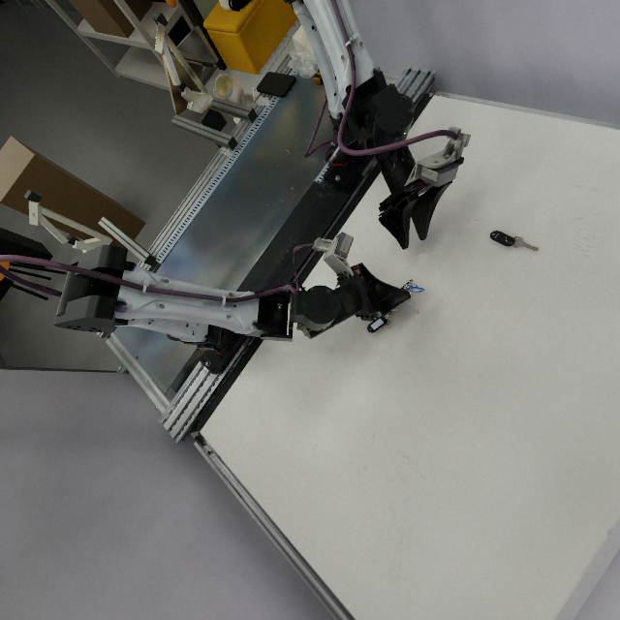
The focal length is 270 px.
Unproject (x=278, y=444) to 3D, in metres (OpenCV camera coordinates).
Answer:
(-0.074, 0.313, 0.619)

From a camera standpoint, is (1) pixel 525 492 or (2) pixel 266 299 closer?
(2) pixel 266 299

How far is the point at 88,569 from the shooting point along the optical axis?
38.5 cm

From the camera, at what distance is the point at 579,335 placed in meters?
0.489

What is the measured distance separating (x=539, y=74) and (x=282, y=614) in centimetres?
126.4

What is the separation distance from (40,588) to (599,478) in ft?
2.728

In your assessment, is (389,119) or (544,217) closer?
(389,119)

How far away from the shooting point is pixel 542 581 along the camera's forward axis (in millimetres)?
427

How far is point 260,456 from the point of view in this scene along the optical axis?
2.054ft

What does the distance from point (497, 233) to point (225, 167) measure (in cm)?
86.4

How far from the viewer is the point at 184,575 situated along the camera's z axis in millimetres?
452

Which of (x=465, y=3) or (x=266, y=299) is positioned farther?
(x=465, y=3)

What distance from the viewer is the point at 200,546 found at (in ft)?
1.674

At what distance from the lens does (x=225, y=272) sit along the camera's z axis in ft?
2.631

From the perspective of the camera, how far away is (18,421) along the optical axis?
1.671ft

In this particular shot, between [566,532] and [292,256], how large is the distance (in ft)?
2.491

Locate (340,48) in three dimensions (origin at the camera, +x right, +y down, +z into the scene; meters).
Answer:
(0.049, -0.418, 0.425)
